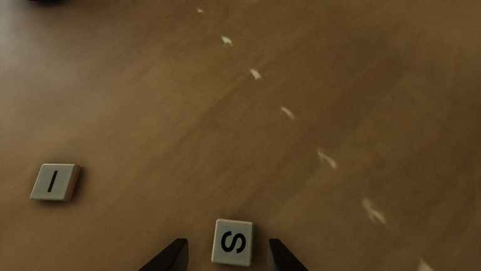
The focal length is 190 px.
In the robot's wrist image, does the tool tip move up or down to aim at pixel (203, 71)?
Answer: Up
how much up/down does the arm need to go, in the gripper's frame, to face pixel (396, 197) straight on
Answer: 8 millimeters up
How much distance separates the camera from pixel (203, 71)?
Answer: 126 millimeters
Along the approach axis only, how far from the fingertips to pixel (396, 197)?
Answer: 28 millimeters
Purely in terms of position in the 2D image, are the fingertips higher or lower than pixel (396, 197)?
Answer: Lower
